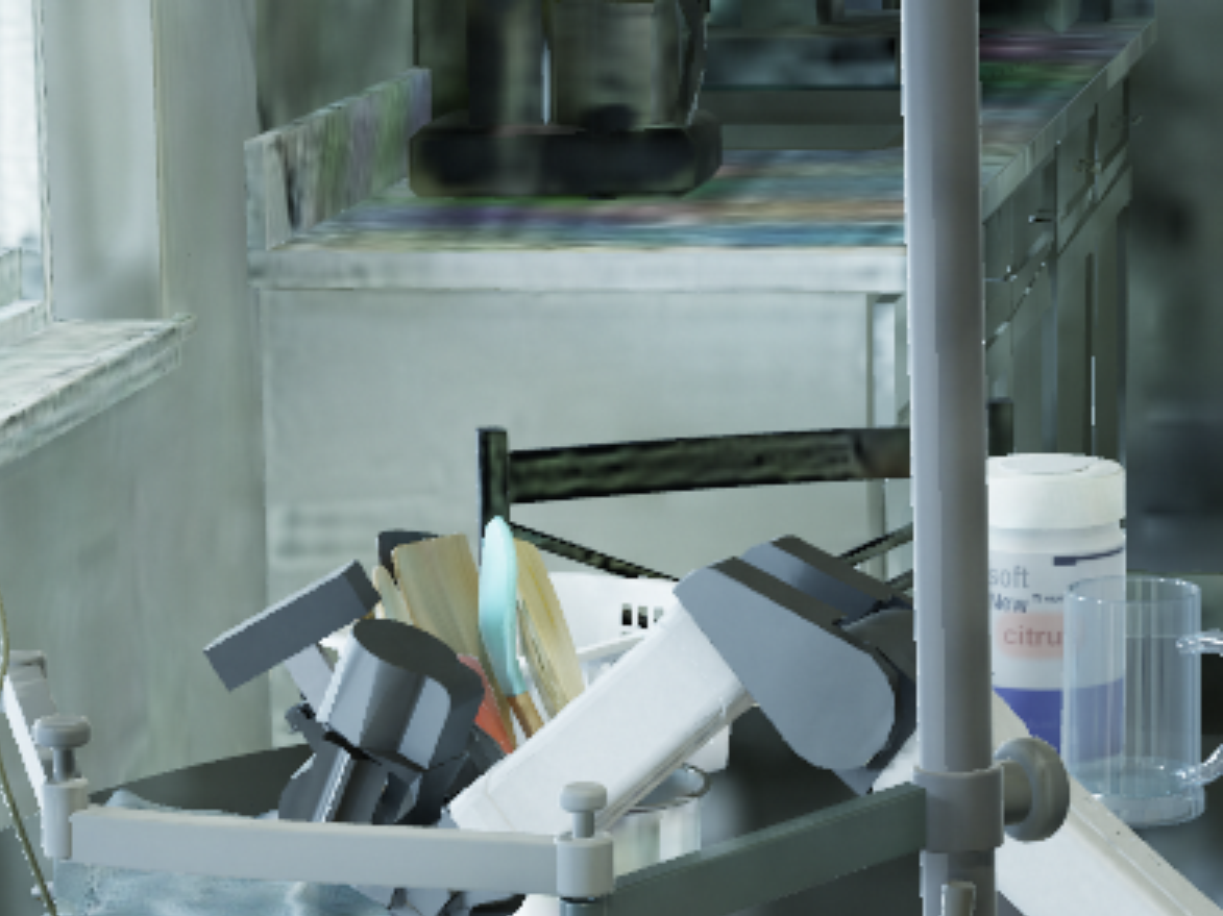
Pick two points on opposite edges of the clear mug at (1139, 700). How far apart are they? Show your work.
Actual size ≈ 8.7 cm
Opposite edges: (1064, 700), (1201, 700)
Apparent size = 1201 - 1064 = 137 px
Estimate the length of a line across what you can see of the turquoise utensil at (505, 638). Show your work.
Actual size ≈ 11.2 cm
Opposite edges: (487, 528), (520, 727)
Apparent size = √((520 - 487)² + (727 - 528)²) = 202 px
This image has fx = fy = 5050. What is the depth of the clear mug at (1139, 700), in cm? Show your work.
Depth = focal length · actual size / apparent size = 5050 · 8.7 / 137 = 320.7 cm
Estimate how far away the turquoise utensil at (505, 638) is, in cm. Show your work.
Depth = focal length · actual size / apparent size = 5050 · 11.2 / 202 = 280.0 cm
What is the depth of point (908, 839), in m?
1.957
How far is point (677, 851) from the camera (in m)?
2.723
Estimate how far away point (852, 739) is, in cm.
233.8
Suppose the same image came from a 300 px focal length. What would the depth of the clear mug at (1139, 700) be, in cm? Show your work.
Depth = focal length · actual size / apparent size = 300 · 8.7 / 137 = 19.1 cm
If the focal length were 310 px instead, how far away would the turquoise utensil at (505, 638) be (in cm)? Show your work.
Depth = focal length · actual size / apparent size = 310 · 11.2 / 202 = 17.2 cm
